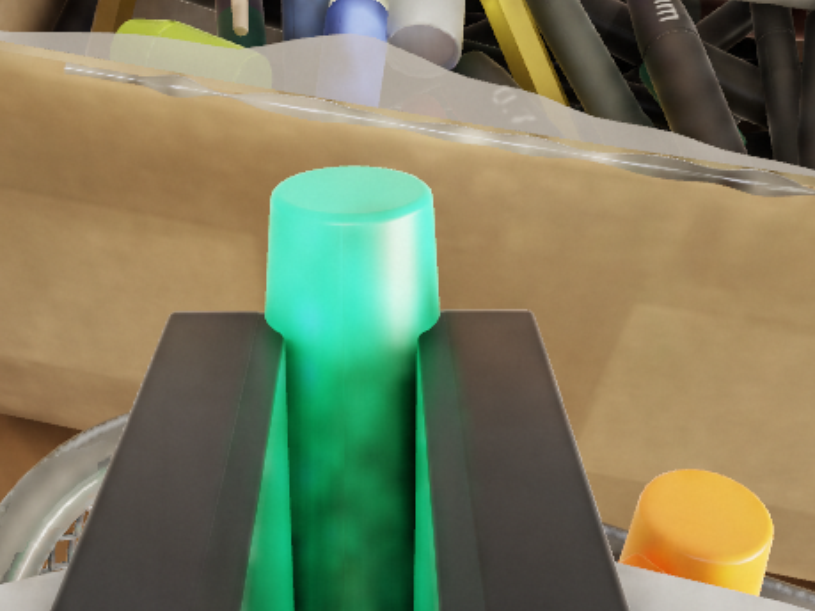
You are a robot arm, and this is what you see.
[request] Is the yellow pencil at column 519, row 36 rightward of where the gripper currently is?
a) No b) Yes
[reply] b
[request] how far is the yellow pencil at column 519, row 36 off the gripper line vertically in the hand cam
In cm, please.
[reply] up 0.3 cm
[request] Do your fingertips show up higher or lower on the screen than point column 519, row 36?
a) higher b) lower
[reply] b
